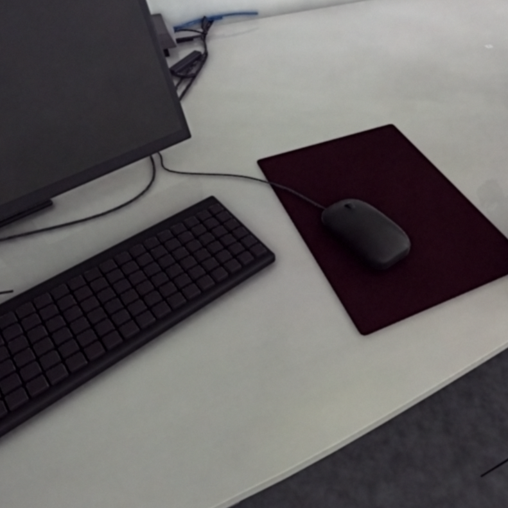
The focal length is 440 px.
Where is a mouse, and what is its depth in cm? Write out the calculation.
Location: (353, 228)
Edge pixels: (351, 248), (382, 213)
Apparent size = sqrt((382 - 351)^2 + (248 - 213)^2) = 47 px
Physical size: about 6.2 cm
Distance from the camera = focal length * physical size / apparent size = 440 * 6.2 / 47 = 58.0 cm
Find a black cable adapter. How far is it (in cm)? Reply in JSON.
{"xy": [178, 67], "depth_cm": 89.7}
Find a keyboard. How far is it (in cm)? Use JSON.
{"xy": [151, 280], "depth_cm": 53.2}
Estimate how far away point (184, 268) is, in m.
0.543
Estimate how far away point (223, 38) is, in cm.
102.9
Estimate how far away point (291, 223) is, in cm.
62.3
